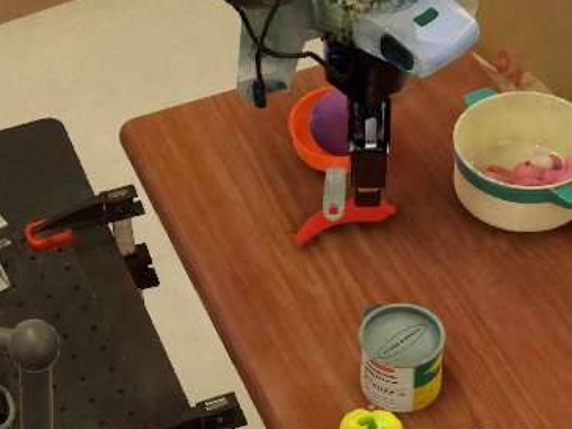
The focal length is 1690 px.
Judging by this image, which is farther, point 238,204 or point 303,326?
point 238,204

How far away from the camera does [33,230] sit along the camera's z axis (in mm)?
1503

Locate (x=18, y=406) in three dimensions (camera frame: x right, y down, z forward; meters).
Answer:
(-0.220, 0.158, 1.379)

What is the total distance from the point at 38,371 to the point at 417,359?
428mm

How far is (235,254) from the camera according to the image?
1448 millimetres

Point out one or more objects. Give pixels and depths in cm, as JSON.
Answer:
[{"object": "cream pot", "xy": [552, 132], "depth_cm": 151.5}, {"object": "clamp", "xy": [121, 213], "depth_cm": 151.8}, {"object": "tin can", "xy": [400, 392], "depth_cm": 130.2}]

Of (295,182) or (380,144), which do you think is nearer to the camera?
(380,144)

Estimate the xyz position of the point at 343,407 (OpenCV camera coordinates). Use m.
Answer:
(0.045, 0.151, 1.325)

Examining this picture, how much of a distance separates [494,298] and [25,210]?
17.64 inches

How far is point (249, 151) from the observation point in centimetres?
154.3

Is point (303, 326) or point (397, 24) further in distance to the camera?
point (303, 326)

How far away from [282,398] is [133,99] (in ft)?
4.93

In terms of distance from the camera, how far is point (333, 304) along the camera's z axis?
1404 millimetres

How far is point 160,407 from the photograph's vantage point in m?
1.39

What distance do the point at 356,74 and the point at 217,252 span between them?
0.23m

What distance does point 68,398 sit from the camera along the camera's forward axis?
1.38m

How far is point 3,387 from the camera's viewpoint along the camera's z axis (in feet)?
4.57

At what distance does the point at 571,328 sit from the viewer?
1.38m
